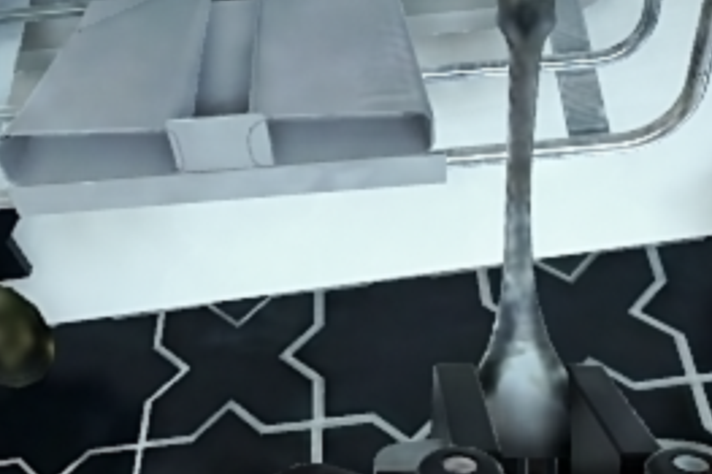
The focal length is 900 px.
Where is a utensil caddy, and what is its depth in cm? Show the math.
Position in the image: (201, 106)
Edges: (30, 95), (419, 64)
Apparent size = √((419 − 30)² + (95 − 64)²) = 390 px
Actual size ≈ 14.9 cm
Distance = focal length × actual size ÷ apparent size = 900 × 14.9 ÷ 390 = 34.4 cm
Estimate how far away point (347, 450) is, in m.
0.504
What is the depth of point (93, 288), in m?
0.580
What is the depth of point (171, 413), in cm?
54.1
